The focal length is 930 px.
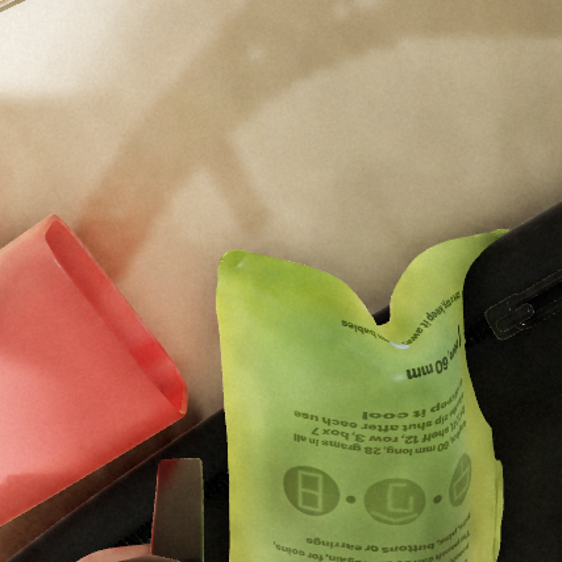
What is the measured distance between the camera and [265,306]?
15.5cm

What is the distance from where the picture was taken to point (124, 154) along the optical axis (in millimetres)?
171

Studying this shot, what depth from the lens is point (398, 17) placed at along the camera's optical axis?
6.53 inches

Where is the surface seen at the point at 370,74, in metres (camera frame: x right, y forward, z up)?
(0.016, 0.169, 0.037)

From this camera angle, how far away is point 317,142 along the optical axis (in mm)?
172

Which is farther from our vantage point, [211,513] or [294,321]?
[211,513]

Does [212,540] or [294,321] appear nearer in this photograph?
[294,321]

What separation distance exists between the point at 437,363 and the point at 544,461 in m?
0.047

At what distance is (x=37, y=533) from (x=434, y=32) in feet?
0.426

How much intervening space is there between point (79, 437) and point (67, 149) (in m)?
0.053

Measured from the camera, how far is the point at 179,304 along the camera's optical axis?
181mm

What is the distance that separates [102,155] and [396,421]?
71 millimetres

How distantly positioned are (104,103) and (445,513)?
0.311 feet

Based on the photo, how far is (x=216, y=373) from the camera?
0.187 m

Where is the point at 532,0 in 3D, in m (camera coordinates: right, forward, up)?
(0.044, 0.166, 0.049)

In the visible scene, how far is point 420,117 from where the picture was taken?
172mm

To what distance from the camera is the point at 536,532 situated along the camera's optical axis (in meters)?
0.195

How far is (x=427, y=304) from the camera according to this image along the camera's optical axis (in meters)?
0.157

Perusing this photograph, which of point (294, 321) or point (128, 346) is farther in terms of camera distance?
point (128, 346)

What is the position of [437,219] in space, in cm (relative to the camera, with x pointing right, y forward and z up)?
(3.0, 17.9, 1.2)

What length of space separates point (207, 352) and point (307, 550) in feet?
0.144
